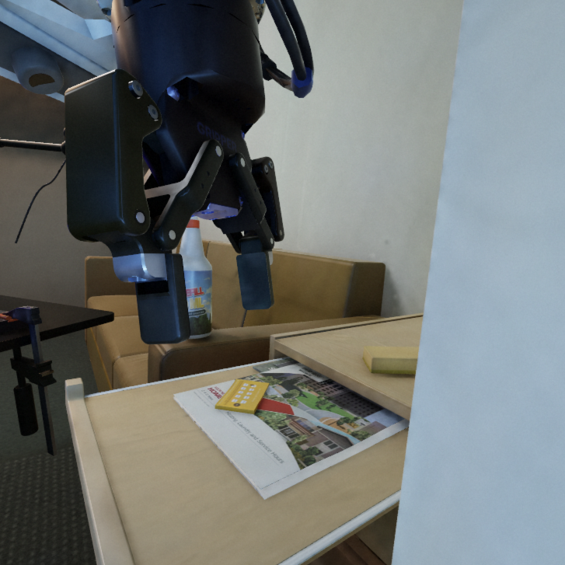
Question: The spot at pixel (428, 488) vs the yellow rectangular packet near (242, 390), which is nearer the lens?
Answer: spot at pixel (428, 488)

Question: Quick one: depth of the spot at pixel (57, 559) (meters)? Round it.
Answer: 0.98

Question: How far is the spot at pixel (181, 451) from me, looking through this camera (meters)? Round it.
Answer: 0.37

